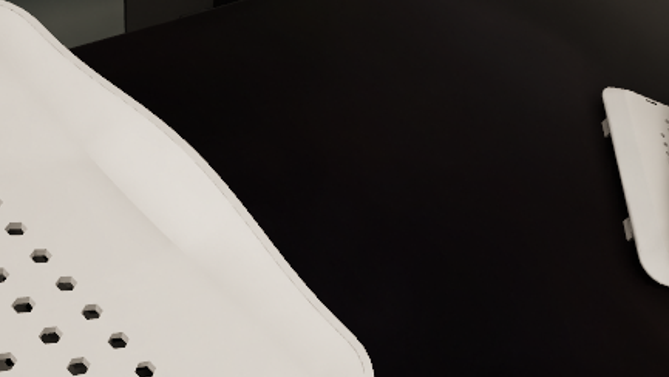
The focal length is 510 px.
Query: If I drew a straight line from the surface at (x=149, y=325) to the surface at (x=229, y=230), how long would it be? Give it in mm.
Result: 19
Query: If I drew a straight line from the surface at (x=2, y=37) to the surface at (x=462, y=62), how long would it be? Give it in mm.
Result: 164
Query: If I drew a straight line from the surface at (x=507, y=244) to the surface at (x=251, y=125), how long would it be? Give it in mm.
Result: 92
Query: Of the surface at (x=149, y=325) and the surface at (x=251, y=125), which sits deeper in the scene?
Result: surface at (x=251, y=125)
